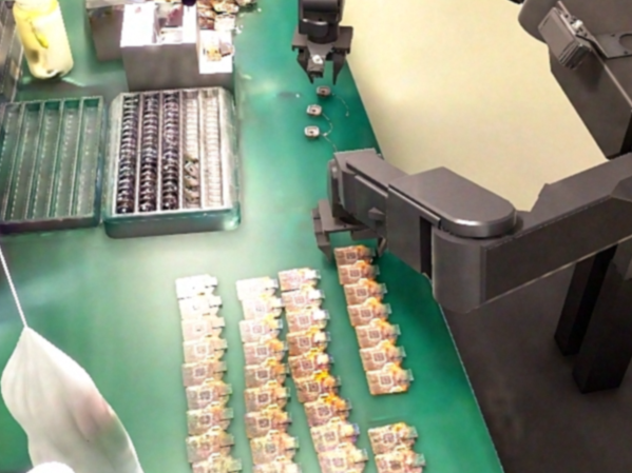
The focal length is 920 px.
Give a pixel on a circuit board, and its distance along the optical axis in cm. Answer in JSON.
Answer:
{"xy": [343, 255], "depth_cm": 142.0}

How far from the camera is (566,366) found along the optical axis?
188.4cm

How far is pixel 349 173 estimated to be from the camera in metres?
1.207

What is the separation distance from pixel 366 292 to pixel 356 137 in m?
0.356

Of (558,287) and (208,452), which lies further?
(558,287)

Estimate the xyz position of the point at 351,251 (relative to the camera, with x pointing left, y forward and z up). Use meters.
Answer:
(-0.055, 1.426, -0.023)

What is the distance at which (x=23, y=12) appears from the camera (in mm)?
1641

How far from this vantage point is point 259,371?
1.275m

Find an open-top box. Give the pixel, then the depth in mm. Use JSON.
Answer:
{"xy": [207, 61], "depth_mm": 1635}

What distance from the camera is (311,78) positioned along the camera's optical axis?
1659 millimetres

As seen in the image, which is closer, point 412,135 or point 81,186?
point 81,186

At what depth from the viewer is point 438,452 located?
3.914ft

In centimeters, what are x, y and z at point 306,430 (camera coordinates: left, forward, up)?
(1.3, 121.7, -25.7)

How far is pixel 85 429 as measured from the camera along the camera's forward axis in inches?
38.41

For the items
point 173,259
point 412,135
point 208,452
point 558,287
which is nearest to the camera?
point 208,452

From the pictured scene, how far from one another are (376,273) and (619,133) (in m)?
0.400

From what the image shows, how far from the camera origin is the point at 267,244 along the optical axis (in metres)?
1.444

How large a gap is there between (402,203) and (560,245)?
18.2 cm

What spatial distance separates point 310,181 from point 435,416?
1.591 feet
